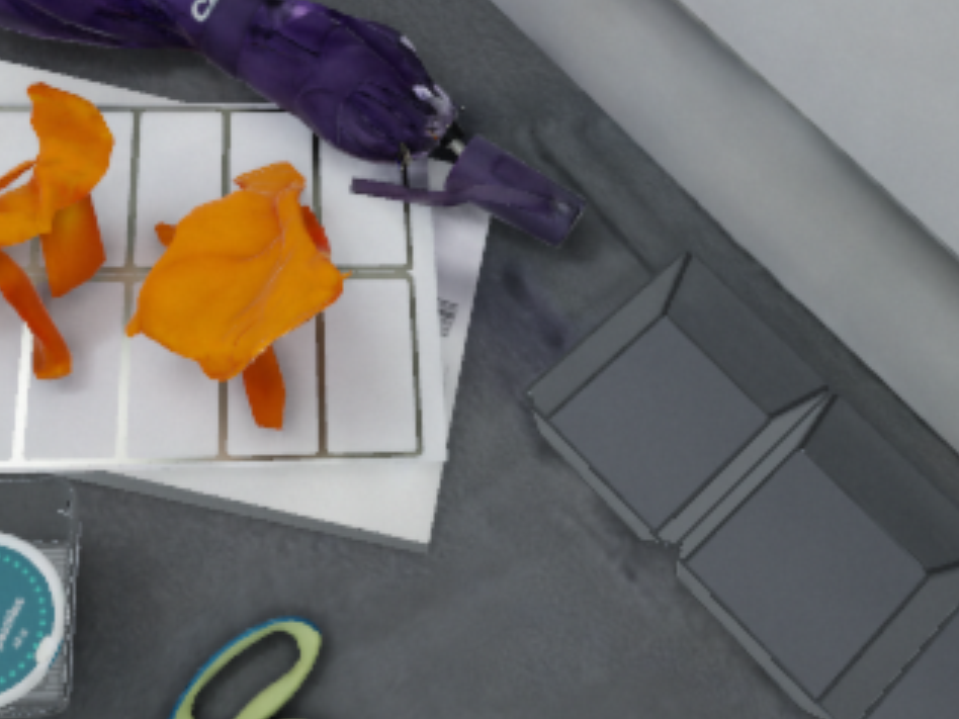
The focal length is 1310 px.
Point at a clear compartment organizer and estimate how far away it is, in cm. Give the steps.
Location: (930, 653)
Opposite edges: (762, 670), (939, 485)
Apparent size = √((939 - 762)² + (670 - 485)²) = 256 px
Real size ≈ 12.7 cm
Distance = focal length · real size / apparent size = 1310 · 12.7 / 256 = 65.0 cm
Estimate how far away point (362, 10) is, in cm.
80.3
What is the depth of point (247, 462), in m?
0.67
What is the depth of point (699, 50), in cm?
68.5
